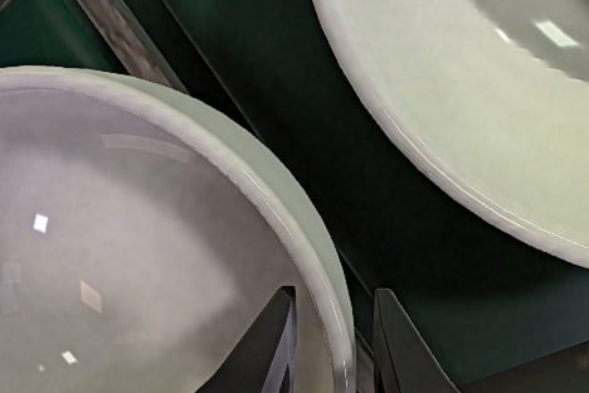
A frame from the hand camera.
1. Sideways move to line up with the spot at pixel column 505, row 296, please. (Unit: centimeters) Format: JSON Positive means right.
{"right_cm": 4.4}
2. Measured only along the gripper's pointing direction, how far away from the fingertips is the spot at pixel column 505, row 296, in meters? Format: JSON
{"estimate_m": 0.021}
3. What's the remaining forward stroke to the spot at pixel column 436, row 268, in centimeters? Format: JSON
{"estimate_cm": 2.6}
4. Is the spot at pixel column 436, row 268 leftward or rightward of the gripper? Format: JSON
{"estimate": "right"}
